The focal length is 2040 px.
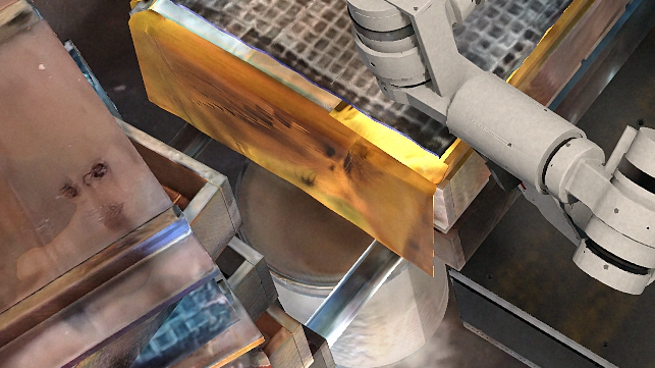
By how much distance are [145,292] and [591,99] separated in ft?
3.152

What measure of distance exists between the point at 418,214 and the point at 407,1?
82.5 centimetres

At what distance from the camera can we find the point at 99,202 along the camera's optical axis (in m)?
2.333

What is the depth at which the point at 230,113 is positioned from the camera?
291.6 centimetres

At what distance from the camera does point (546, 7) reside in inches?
109.90

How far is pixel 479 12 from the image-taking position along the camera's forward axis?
280.9 cm

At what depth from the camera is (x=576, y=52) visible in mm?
2844

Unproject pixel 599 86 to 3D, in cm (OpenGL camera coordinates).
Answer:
(39.8, 14.3, -298.2)

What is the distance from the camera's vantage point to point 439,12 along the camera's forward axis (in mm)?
1975

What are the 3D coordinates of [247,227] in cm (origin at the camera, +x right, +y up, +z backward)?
(-12.3, -6.7, -310.5)

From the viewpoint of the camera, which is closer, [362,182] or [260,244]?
[362,182]

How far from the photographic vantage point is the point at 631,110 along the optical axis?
301.6 cm

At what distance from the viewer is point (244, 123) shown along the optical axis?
2.907m

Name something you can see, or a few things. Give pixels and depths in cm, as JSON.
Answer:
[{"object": "blue gridded sheet", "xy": [199, 305], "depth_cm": 237.6}]

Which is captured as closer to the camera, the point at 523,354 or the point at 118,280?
the point at 118,280

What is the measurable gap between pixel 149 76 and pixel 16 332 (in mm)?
827

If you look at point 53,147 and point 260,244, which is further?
point 260,244

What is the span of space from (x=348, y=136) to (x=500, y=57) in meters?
0.232
